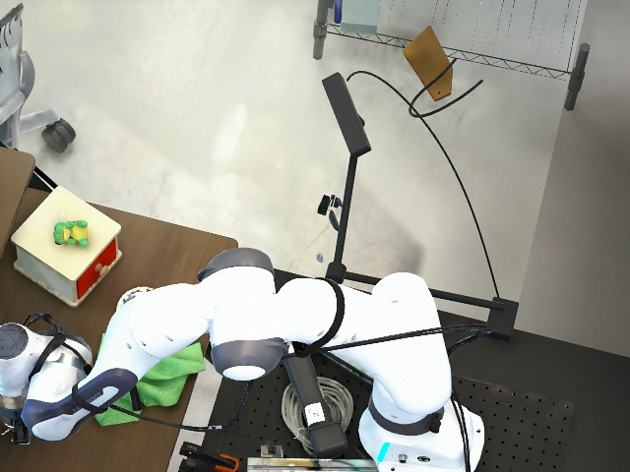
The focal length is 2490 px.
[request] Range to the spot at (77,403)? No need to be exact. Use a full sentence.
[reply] The spot at (77,403) has a depth from the camera of 13 ft.
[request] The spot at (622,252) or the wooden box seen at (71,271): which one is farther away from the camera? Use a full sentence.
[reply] Of the pair the spot at (622,252) and the wooden box seen at (71,271), the one farther out is the spot at (622,252).
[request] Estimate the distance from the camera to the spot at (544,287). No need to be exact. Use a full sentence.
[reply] From where the picture was taken, the spot at (544,287) is about 18 ft away.
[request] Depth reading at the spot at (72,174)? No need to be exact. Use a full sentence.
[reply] The estimated depth of the spot at (72,174) from the camera is 19 ft.
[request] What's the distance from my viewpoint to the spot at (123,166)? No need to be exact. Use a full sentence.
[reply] Measured from the camera, the spot at (123,166) is 19 ft away.
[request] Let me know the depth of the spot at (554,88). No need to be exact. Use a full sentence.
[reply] The range from the camera to the spot at (554,88) is 19 ft.
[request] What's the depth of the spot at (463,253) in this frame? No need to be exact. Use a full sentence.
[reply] Along the camera's viewing axis, the spot at (463,253) is 18 ft out.
